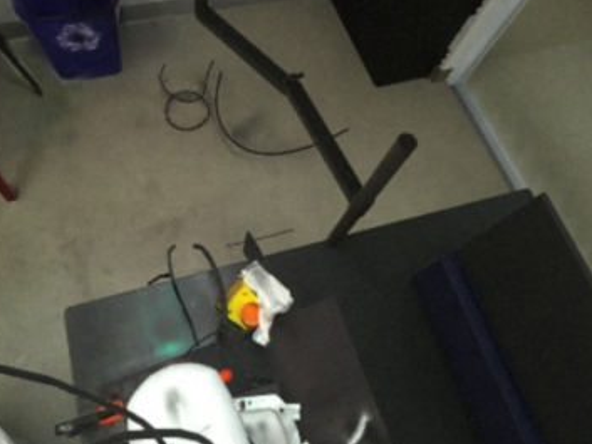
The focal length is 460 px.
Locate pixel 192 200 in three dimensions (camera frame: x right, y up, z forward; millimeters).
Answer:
(-417, 88, 1799)

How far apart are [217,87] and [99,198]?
0.698 metres

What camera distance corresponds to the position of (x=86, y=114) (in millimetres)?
1854

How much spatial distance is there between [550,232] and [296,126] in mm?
1494

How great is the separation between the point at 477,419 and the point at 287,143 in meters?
1.371

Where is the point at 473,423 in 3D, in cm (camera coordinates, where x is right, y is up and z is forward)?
(33.4, -38.0, 88.5)

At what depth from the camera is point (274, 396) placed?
78.7 centimetres

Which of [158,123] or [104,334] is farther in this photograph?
[158,123]

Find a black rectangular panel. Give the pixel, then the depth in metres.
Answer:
(500, 349), 0.791 metres

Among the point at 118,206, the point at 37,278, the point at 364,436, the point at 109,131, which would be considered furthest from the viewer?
the point at 109,131

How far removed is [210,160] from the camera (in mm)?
1880

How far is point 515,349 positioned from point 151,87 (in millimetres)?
1742

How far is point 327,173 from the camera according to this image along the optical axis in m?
1.958

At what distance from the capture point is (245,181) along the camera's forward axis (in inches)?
73.71

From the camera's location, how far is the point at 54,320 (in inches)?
60.79

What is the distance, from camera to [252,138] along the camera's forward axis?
1.956m

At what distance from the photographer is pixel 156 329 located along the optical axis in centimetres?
84.3

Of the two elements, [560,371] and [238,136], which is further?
[238,136]
